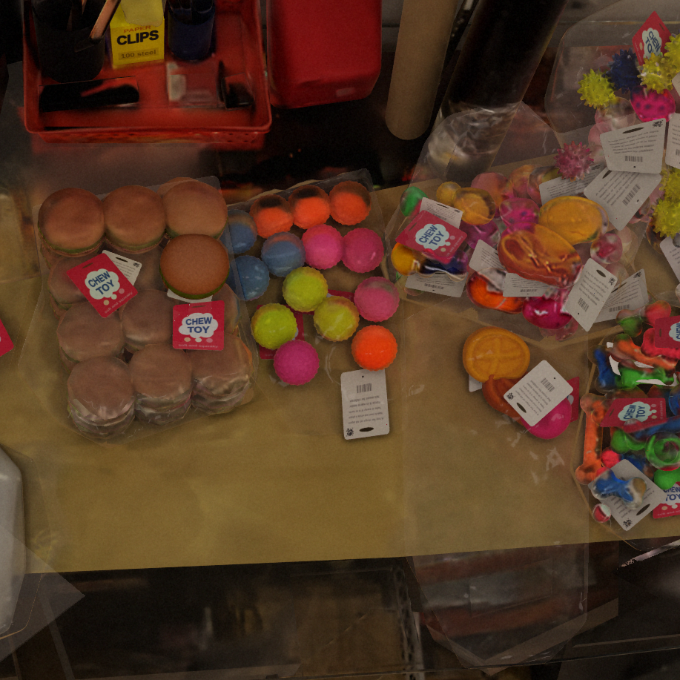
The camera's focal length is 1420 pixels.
sensor-to-point <302, 58> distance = 1.98 m
viewer distance to the hamburger toy at pixel <65, 213> = 1.80 m
lens-to-point <85, 243> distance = 1.80 m
point <210, 392> camera depth = 1.80 m
Euclidean distance point <302, 58> to point <106, 6> = 0.28 m
point <142, 53> z-depth = 2.05 m
